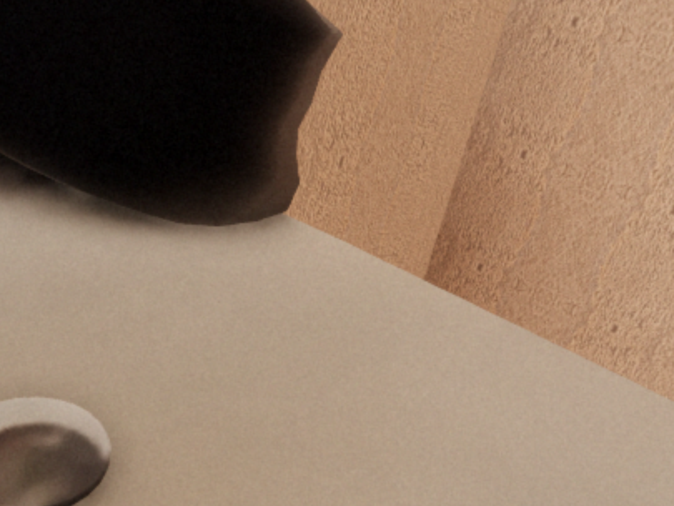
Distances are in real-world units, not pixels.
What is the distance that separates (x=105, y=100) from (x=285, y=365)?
115 mm

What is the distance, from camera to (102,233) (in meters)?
0.241

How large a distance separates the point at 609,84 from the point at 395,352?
1244 mm

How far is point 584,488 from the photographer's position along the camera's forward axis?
177mm

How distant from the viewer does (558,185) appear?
1371 mm

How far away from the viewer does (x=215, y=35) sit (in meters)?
0.232

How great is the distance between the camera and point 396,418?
18.3cm

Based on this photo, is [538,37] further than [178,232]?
Yes

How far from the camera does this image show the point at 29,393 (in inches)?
5.98

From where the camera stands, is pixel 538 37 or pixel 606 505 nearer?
pixel 606 505

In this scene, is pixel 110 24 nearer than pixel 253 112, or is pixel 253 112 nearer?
pixel 110 24

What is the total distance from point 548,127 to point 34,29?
1280 millimetres

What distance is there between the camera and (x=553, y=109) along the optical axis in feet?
4.413

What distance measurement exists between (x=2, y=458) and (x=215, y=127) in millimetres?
155

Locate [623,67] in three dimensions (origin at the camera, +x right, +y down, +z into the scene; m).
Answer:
(0.559, -0.362, 1.267)

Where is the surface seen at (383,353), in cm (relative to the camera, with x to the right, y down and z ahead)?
(1.6, 3.4, 21.3)

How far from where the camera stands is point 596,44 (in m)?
1.282

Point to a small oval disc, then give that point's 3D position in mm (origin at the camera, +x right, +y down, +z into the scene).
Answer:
(2, 448), at (-70, 41, 130)
